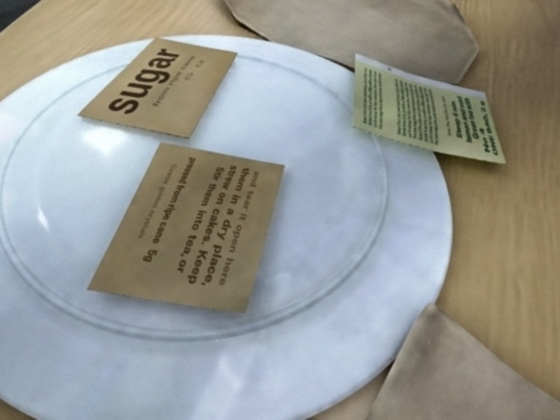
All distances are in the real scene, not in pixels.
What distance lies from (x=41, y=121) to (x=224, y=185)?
82 mm

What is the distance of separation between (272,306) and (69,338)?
5.7 cm

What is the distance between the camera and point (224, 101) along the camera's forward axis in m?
0.179

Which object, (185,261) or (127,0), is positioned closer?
(185,261)

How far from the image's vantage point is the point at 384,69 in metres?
0.204

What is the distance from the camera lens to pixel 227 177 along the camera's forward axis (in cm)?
14.9

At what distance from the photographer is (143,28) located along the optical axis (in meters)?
0.229

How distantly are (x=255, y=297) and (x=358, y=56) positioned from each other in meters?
0.132

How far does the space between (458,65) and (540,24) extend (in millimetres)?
79

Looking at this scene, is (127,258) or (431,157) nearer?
(127,258)

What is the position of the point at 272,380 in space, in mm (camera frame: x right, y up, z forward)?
(-2, -45, 116)

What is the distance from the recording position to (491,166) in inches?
7.14

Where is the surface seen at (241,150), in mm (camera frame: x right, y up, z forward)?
(-15, 22, 162)

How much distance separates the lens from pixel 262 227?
0.137 meters

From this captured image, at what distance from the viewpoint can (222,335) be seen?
0.120 meters

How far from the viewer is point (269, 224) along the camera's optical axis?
0.452ft

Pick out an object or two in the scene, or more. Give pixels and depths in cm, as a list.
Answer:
- pale green packet (379, 105): 18.4 cm
- tan packet (169, 256): 12.6 cm
